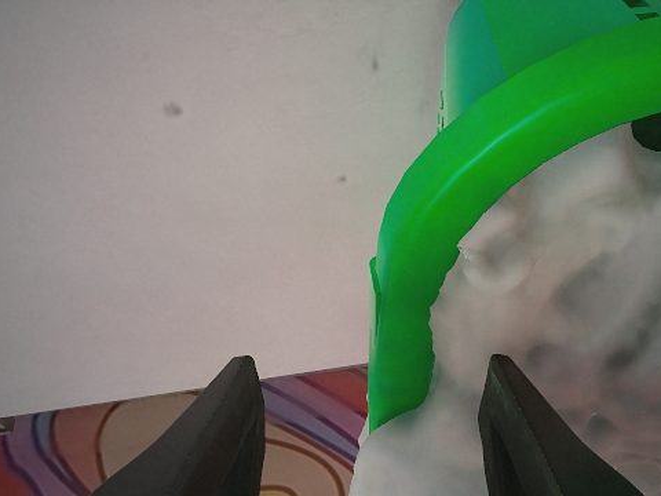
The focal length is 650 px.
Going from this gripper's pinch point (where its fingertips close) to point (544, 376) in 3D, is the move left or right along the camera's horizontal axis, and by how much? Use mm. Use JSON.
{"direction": "right", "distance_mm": 40}

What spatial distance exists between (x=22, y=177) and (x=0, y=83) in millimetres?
43

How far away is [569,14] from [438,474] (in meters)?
0.12

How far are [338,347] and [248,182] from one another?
5.76 inches

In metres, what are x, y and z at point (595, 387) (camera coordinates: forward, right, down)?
(0.149, 0.062, 0.033)

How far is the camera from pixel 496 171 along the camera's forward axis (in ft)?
0.39

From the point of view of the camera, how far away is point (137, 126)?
0.23m

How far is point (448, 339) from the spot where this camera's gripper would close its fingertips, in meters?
0.02

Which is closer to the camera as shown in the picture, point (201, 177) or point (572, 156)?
point (572, 156)

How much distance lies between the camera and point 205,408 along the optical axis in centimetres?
12.2

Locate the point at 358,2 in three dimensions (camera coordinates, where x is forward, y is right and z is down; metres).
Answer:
(0.204, 0.009, -0.077)

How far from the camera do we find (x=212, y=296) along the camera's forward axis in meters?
0.32

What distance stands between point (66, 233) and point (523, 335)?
202 millimetres

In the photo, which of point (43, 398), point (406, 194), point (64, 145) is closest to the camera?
point (406, 194)

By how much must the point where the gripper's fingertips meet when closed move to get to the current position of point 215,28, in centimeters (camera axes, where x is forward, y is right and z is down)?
(6.3, -4.5, -9.7)

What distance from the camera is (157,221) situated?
0.28m

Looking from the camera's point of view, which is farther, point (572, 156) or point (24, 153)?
point (24, 153)

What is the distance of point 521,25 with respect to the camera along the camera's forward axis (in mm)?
159

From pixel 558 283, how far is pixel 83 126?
6.74 inches

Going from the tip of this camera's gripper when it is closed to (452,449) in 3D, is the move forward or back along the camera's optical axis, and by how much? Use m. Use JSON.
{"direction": "forward", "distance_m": 0.028}

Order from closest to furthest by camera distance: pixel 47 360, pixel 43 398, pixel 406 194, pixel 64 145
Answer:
pixel 406 194 < pixel 64 145 < pixel 47 360 < pixel 43 398

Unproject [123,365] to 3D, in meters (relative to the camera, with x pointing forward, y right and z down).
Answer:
(0.366, -0.113, 0.064)

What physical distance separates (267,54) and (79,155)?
81 mm

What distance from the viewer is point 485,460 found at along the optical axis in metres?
0.14

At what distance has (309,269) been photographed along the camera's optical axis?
313mm

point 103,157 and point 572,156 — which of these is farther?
point 103,157

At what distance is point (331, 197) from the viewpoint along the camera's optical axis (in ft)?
0.90
